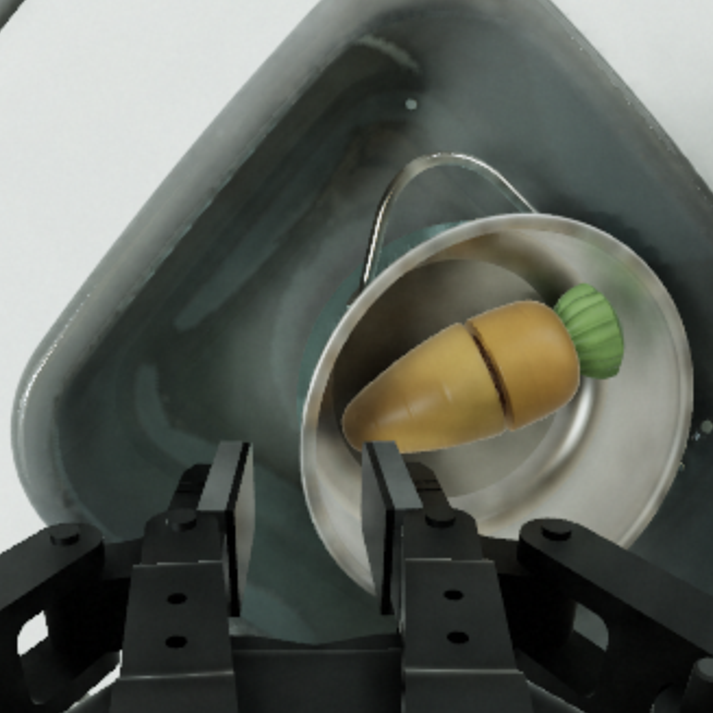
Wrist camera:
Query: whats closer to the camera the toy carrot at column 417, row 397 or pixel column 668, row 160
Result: pixel column 668, row 160
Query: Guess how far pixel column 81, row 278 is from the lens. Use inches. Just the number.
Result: 6.1
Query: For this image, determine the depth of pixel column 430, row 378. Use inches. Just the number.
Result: 8.2
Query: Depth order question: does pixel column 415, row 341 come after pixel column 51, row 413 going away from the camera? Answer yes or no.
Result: yes
